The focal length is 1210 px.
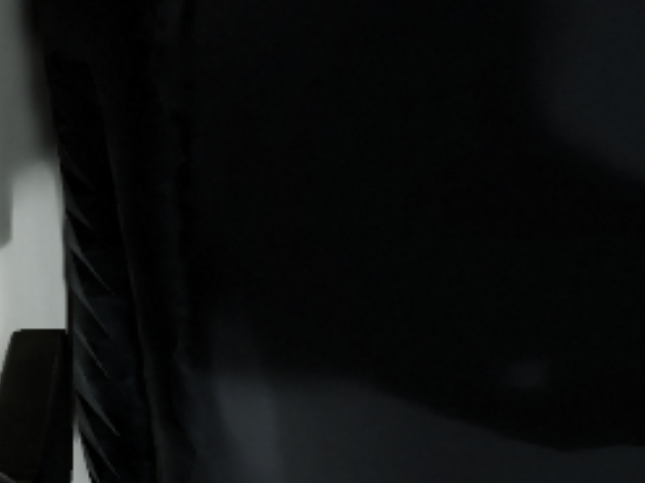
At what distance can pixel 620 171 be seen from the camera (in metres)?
0.141

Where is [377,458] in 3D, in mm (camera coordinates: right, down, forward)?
(7, 29, 162)

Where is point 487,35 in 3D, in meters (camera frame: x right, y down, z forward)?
(0.017, -0.022, 0.133)

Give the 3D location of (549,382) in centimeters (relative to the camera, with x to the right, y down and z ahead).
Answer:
(2.8, 1.7, 15.2)

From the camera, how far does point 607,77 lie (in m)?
0.135

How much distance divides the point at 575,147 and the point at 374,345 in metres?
0.035

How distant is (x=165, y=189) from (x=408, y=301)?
0.034 metres

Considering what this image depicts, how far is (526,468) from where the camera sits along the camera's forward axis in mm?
160

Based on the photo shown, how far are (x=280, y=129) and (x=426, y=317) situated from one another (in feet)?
0.097

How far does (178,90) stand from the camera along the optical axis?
0.485 ft

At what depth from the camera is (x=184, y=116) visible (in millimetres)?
149

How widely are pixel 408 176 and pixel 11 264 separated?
0.282 ft

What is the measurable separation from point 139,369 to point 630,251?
83 millimetres

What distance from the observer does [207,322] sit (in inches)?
6.39

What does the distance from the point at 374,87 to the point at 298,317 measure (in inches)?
1.30

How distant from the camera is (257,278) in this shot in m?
0.154

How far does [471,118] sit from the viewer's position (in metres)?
0.138

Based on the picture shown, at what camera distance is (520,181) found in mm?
141
